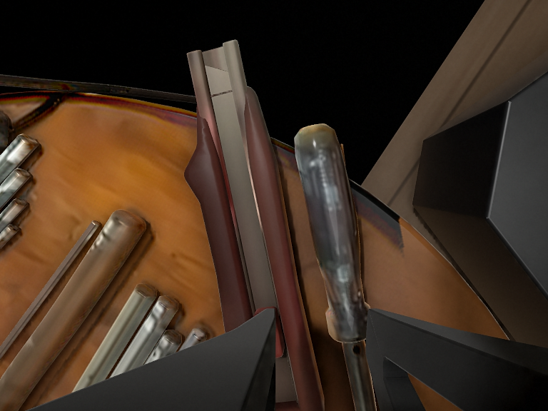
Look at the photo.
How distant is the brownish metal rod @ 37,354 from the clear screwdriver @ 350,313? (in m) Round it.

0.13 meters.

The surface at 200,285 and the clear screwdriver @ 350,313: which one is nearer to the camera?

The clear screwdriver @ 350,313.

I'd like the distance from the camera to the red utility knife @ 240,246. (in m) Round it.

0.13 meters.

